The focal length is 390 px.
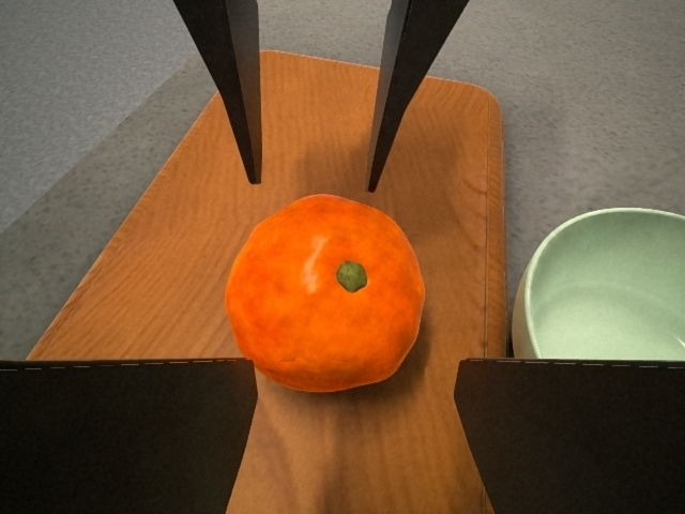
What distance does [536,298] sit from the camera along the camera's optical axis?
198 millimetres

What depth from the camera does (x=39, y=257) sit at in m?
0.22

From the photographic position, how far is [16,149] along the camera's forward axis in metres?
1.40

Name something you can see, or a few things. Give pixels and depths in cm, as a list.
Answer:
- orange (320,272): 11.4 cm

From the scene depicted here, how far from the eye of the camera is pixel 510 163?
28.5 cm

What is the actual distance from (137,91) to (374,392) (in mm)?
1857

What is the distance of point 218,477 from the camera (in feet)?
0.21

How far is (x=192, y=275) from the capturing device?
19.8 cm

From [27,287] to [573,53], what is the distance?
48.4 centimetres

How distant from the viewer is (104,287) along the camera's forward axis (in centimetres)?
19.2

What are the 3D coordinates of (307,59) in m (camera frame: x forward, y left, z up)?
(0.317, 0.029, 0.162)

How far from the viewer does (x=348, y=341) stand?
0.12 metres

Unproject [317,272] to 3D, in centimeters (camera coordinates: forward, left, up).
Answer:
(11.4, 0.7, -0.5)

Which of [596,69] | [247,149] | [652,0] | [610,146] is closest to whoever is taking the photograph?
[247,149]

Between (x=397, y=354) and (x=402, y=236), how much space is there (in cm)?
4.1

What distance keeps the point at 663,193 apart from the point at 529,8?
0.28 metres

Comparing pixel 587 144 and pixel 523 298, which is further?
pixel 587 144

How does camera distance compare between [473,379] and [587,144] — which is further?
[587,144]
